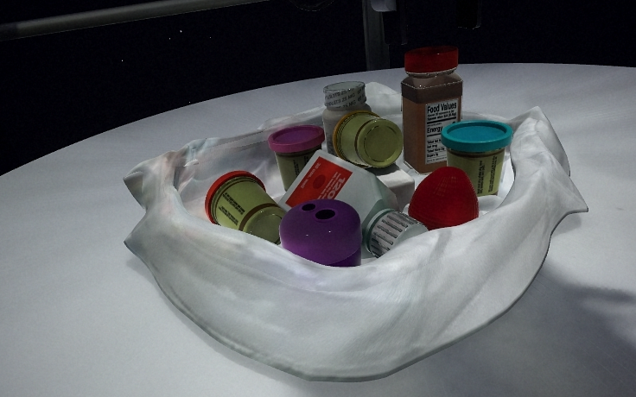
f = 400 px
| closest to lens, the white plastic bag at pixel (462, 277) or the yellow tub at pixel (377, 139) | the white plastic bag |
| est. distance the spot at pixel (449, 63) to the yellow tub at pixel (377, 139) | 92 millimeters |
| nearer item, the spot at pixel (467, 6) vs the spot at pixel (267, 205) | the spot at pixel (267, 205) |
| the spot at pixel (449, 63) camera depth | 329 millimeters |
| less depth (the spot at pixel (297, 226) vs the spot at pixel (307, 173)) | the spot at pixel (297, 226) |
